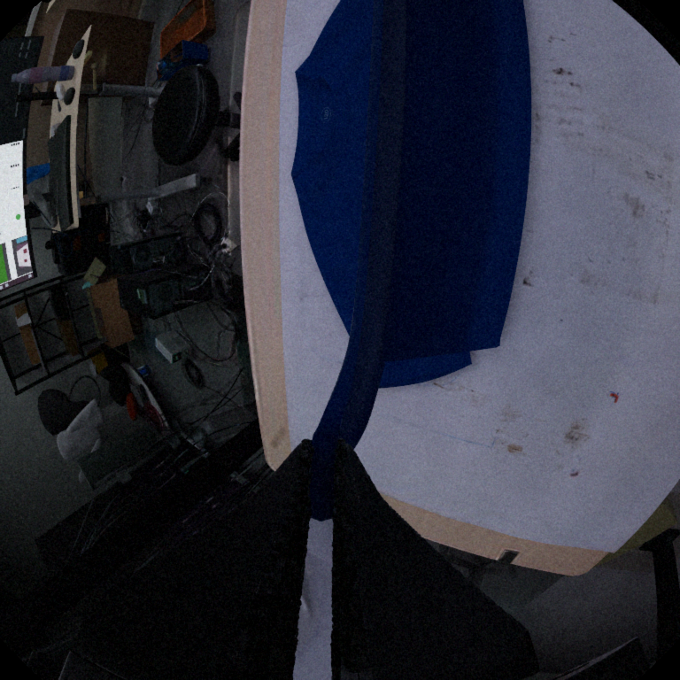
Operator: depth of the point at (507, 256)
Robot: Maybe 199 millimetres.
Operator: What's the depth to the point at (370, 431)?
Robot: That's 354 millimetres.
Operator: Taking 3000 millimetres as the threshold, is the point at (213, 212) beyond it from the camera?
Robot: no
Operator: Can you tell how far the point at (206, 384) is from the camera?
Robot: Looks like 1830 millimetres.
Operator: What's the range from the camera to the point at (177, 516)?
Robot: It's roughly 763 millimetres from the lens.
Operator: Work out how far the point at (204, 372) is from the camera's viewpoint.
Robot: Depth: 1791 millimetres.
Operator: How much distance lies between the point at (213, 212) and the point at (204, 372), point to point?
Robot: They're about 993 millimetres apart.
